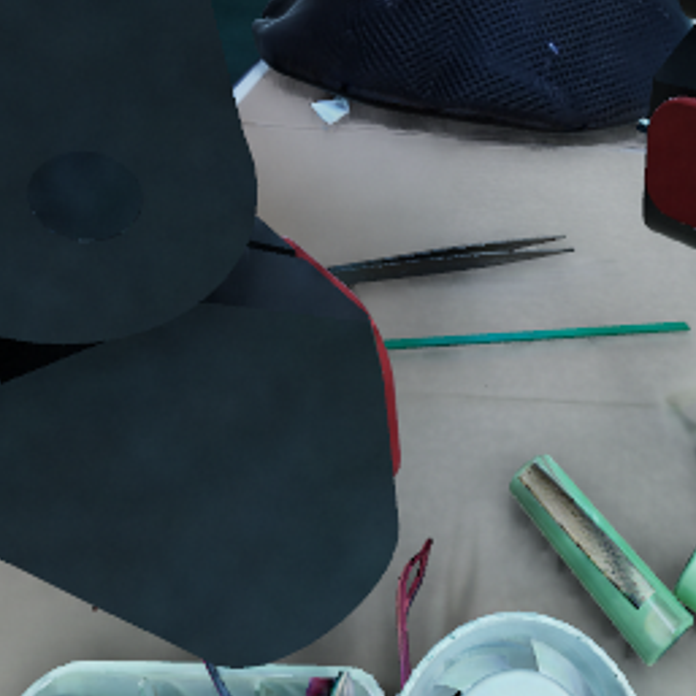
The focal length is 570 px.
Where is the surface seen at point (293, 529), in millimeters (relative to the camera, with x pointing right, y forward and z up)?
(-3, 70, -19)

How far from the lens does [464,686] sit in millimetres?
100

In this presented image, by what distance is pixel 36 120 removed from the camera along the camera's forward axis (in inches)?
1.52

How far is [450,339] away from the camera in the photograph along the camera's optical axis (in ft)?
0.612

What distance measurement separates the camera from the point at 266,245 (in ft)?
0.240

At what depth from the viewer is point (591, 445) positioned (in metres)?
0.153

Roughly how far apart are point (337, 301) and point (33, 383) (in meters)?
0.026

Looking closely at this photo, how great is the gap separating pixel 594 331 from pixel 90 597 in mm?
163

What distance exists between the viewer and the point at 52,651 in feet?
0.478

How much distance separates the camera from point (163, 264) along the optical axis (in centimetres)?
4.6

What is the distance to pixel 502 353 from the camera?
0.182 m

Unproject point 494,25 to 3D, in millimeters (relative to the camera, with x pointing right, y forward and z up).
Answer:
(79, 267, 168)

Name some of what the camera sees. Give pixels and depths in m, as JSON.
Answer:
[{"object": "green battery", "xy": [613, 570], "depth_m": 0.114}]
